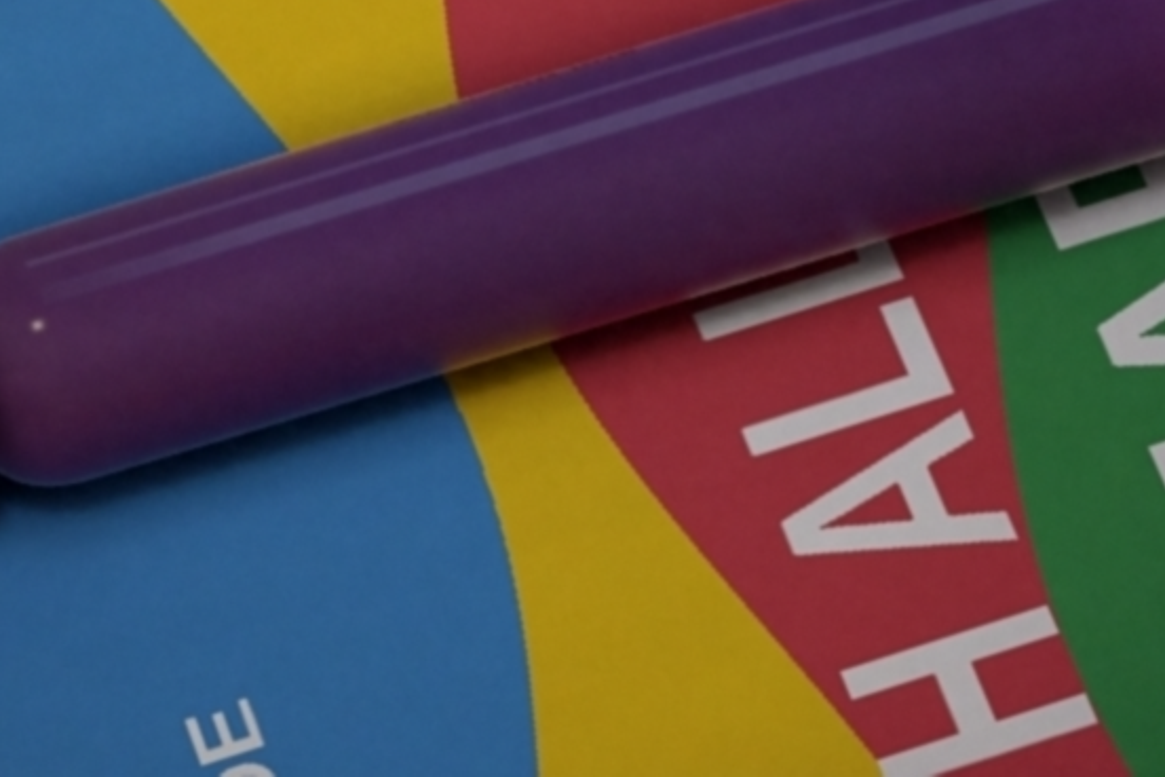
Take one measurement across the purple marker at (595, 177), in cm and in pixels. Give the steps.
True span ≈ 1.8 cm
Edge pixels: (563, 69), (637, 314)
Apparent span = √((637 − 563)² + (314 − 69)²) = 256 px
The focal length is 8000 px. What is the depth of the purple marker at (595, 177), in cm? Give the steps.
Distance from the camera = focal length × true span ÷ apparent span = 8000 × 1.8 ÷ 256 = 56.2 cm
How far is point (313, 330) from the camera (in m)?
0.55
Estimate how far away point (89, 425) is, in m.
0.55
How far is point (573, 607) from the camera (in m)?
0.55
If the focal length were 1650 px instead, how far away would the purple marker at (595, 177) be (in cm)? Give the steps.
Distance from the camera = focal length × true span ÷ apparent span = 1650 × 1.8 ÷ 256 = 11.6 cm
